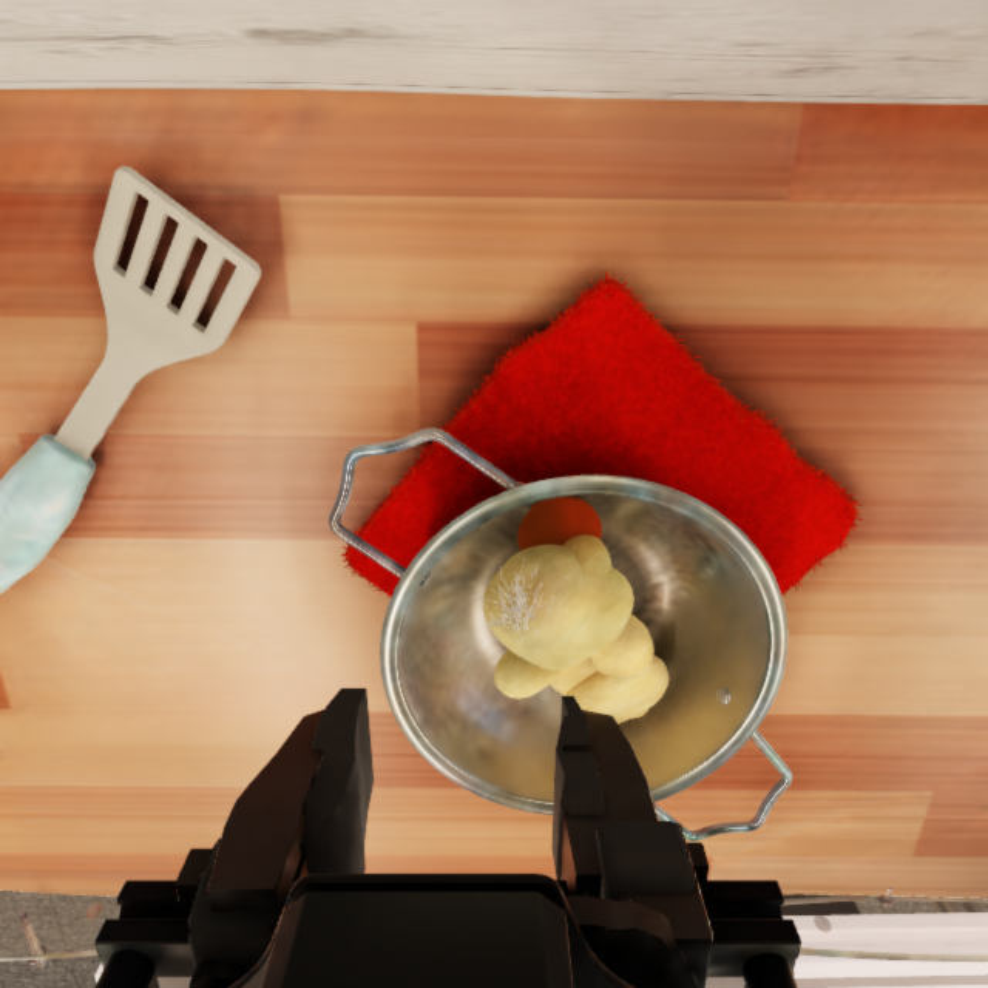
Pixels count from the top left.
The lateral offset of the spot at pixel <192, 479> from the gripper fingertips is 73 mm left.
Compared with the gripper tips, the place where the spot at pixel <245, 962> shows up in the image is lower.
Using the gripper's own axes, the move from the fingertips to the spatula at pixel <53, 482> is 104 mm left, 31 mm up and 55 mm forward.
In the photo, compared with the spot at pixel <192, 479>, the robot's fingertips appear lower.
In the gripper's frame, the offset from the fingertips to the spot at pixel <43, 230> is 97 mm left, 89 mm up and 65 mm forward.
